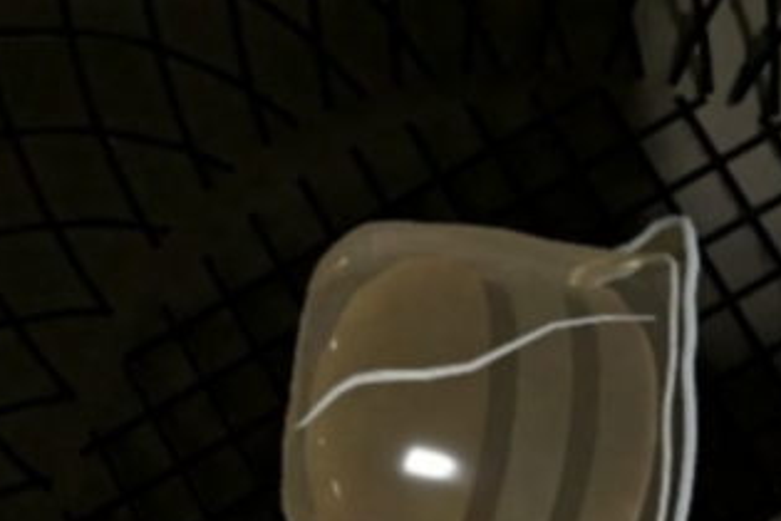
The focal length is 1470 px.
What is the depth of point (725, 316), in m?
0.142
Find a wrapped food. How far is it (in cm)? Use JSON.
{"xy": [427, 485], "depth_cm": 11.1}
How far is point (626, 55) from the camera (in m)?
0.146
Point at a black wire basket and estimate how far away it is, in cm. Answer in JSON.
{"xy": [762, 353], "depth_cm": 13.9}
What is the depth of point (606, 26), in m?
0.146
